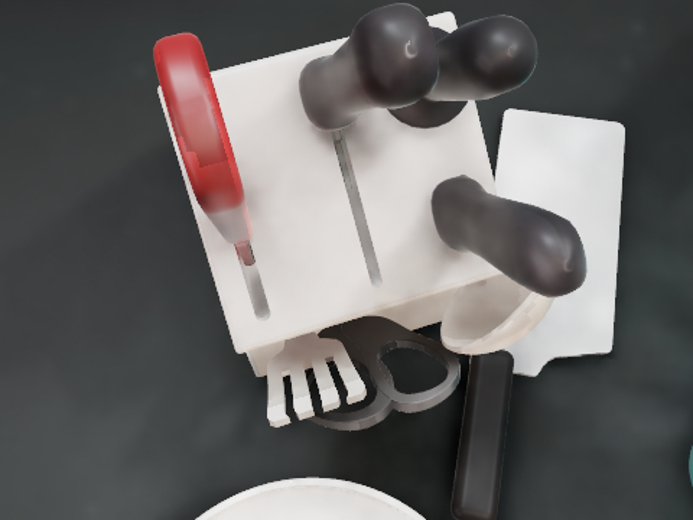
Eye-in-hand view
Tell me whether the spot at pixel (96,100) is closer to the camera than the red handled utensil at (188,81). No
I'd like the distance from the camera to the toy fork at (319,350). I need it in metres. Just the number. 0.208
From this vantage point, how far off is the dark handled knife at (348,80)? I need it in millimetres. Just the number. 139
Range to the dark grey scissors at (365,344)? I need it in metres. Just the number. 0.227
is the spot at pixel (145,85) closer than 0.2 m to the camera No
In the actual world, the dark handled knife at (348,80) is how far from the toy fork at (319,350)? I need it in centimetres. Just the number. 8.9
